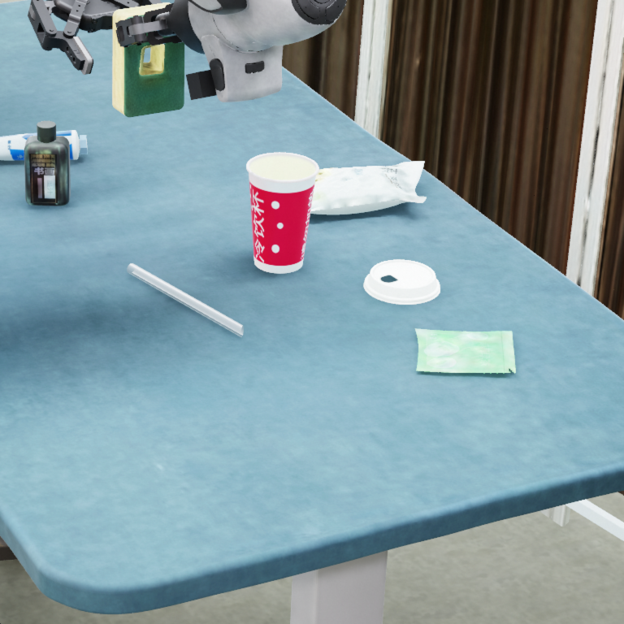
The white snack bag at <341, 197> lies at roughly 2.28 m from the camera.
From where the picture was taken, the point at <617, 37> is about 2.76 m away.
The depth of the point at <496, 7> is 2.95 m.
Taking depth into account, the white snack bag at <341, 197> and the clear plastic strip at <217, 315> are 0.29 m apart.
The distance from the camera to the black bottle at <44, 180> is 2.27 m.
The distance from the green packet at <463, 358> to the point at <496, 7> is 1.08 m.
